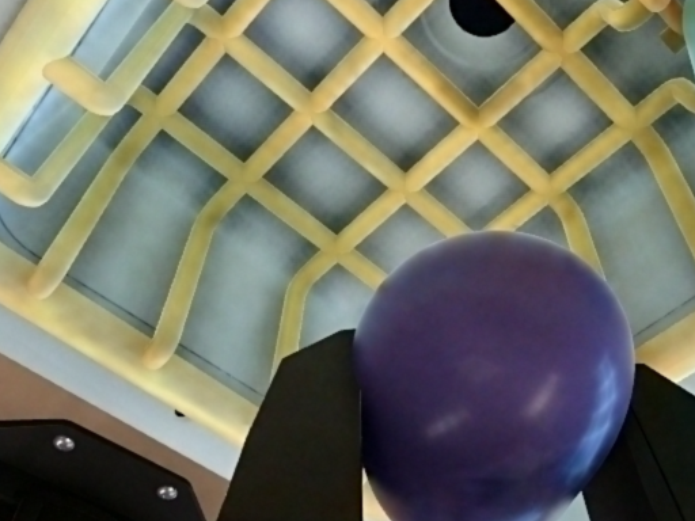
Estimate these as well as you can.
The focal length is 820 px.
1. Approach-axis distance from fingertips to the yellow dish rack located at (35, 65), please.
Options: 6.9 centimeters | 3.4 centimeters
3.4 centimeters
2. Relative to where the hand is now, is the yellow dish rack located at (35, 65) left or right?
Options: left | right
left
